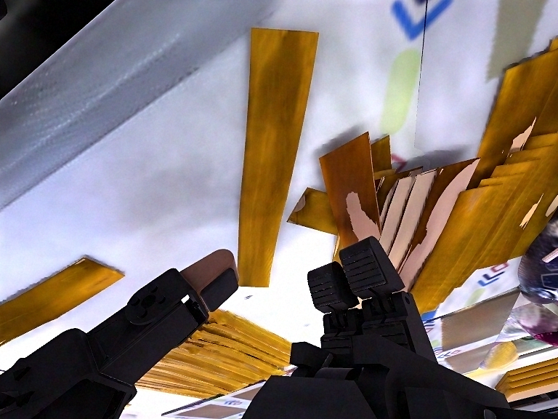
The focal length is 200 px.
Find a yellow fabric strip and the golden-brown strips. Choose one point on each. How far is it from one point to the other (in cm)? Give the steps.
Yellow fabric strip: at (276, 70), depth ≈ 10.0 cm
Golden-brown strips: at (182, 390), depth ≈ 33.7 cm
Difference in the image plane ≈ 40.6 cm
Depth difference = 33.7 - 10.0 = 23.7 cm
Total distance = sqrt(difference in the image plane^2 + depth difference^2) = sqrt(40.6^2 + 23.7^2) = 47.0 cm
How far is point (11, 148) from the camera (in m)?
0.110
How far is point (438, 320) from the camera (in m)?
0.311
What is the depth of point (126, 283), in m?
0.181
